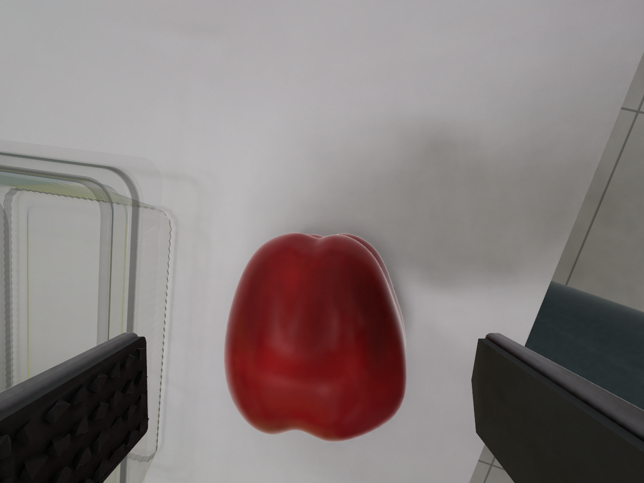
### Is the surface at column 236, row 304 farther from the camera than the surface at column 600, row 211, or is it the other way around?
It would be the surface at column 600, row 211.

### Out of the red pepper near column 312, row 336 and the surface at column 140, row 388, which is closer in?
Pretty sure it's the surface at column 140, row 388.

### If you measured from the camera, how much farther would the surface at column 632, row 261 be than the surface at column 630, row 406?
It's 29.7 inches farther away.

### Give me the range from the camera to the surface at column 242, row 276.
Roughly 4.3 inches from the viewpoint.

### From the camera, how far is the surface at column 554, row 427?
I'd say 1.7 inches.

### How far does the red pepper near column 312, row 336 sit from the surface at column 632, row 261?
It's about 46.2 inches.

